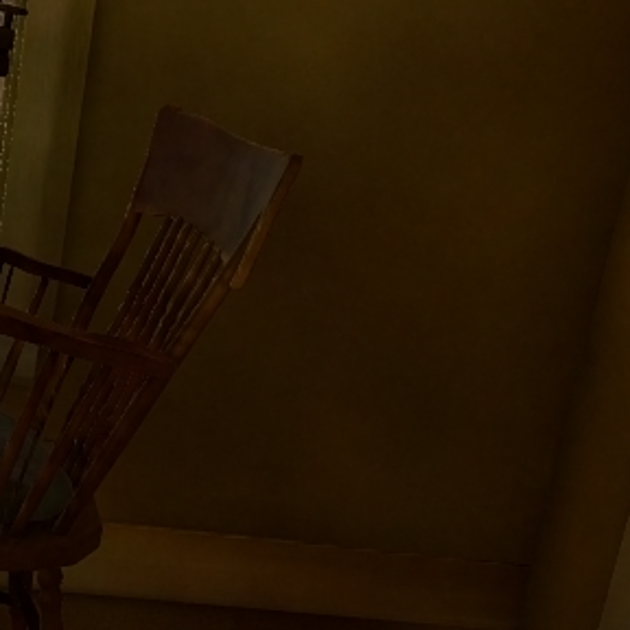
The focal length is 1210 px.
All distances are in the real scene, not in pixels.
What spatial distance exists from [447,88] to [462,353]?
500 millimetres

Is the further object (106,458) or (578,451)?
(578,451)

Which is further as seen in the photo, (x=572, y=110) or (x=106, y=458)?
(x=572, y=110)

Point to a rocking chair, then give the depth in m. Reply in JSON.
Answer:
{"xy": [215, 169], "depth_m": 1.702}

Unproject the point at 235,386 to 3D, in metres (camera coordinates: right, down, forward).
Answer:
(-0.152, 0.135, 2.292)

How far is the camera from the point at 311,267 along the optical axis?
2.29 m

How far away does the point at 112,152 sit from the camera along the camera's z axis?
215.7 cm

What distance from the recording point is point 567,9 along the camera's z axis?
2.31 metres

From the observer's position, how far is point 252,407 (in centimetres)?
230.8

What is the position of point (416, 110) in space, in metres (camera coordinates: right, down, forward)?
(0.184, -0.370, 2.277)

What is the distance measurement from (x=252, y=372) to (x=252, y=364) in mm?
17

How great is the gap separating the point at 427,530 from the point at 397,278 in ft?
1.72

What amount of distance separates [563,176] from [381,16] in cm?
46.5

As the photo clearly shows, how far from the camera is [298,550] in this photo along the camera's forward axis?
7.785 feet

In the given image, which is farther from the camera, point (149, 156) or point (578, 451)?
point (578, 451)

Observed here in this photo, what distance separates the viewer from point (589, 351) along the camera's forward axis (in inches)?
95.70

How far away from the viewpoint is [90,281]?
1.84m

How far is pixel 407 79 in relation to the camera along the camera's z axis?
2263mm
